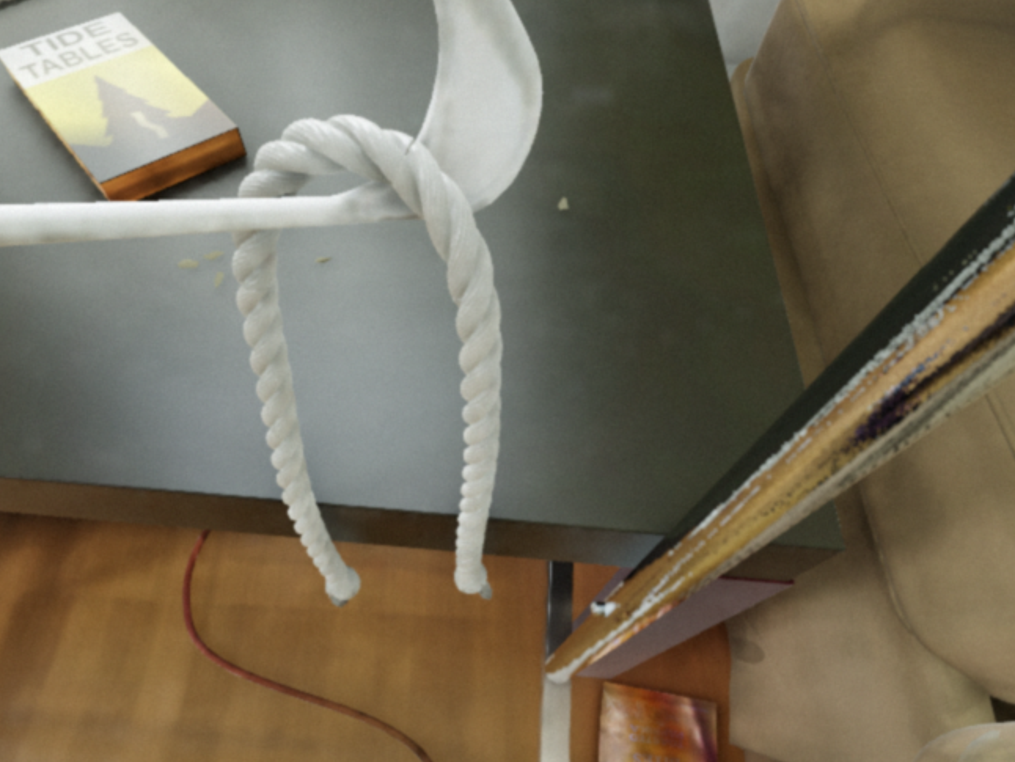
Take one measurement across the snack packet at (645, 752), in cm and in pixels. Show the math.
Real span ≈ 12.3 cm
Edge pixels: (598, 747), (717, 760)
Span in the image = √((717 − 598)² + (760 − 747)²) = 120 px
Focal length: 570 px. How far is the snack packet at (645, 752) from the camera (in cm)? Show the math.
Distance = focal length × real span ÷ span in the image = 570 × 12.3 ÷ 120 = 58.4 cm
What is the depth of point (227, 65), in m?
0.42
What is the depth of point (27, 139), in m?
0.38
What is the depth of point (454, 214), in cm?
13.4
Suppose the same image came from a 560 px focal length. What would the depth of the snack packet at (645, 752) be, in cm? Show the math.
Distance = focal length × real span ÷ span in the image = 560 × 12.3 ÷ 120 = 57.4 cm
